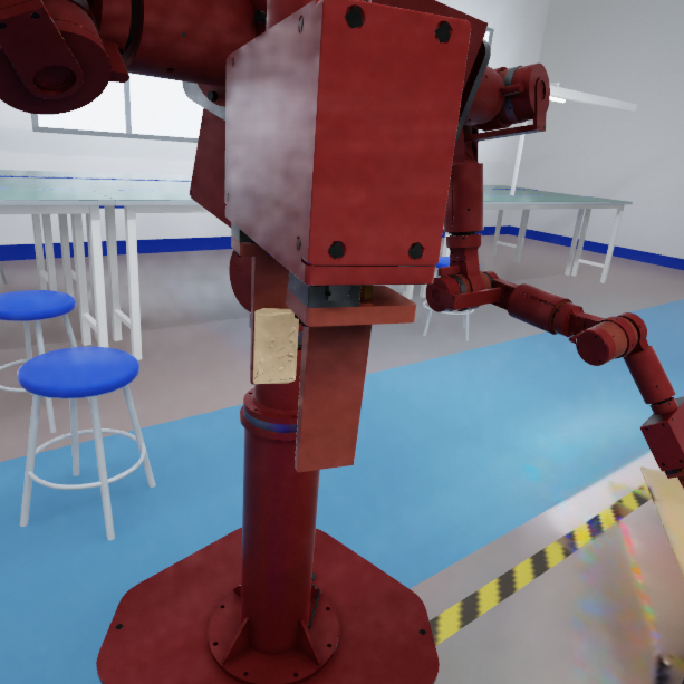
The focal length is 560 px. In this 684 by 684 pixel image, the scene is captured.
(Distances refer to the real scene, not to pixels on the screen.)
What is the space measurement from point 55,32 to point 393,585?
1.15m

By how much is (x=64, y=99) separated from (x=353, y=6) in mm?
381

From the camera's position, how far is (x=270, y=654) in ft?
3.32

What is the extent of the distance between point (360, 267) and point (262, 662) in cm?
103.3

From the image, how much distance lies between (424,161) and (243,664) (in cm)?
105.5

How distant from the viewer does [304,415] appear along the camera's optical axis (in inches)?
8.08

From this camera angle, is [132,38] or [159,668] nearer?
[132,38]

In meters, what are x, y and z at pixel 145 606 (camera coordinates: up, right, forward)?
(-0.523, -0.389, 1.103)

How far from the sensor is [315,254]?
0.520ft

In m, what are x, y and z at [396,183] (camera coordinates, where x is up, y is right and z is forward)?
(0.045, 0.016, 0.160)

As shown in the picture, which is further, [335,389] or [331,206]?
[335,389]

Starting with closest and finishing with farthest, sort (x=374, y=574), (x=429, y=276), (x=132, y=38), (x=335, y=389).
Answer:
1. (x=429, y=276)
2. (x=335, y=389)
3. (x=132, y=38)
4. (x=374, y=574)

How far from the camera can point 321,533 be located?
135.1cm

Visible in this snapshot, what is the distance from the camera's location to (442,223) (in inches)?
6.67

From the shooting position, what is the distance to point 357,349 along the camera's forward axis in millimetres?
202

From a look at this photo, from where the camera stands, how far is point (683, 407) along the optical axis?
89.7 cm

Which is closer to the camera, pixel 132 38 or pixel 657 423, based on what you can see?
pixel 132 38

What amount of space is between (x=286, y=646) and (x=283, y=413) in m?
0.47

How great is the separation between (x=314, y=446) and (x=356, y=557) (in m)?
1.17

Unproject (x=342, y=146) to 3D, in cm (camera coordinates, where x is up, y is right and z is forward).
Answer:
(5.3, 0.0, 15.1)

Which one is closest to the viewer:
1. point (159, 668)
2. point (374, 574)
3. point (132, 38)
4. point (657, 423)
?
point (132, 38)

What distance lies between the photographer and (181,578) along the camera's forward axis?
3.871 feet

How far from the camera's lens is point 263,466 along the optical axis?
2.905 feet
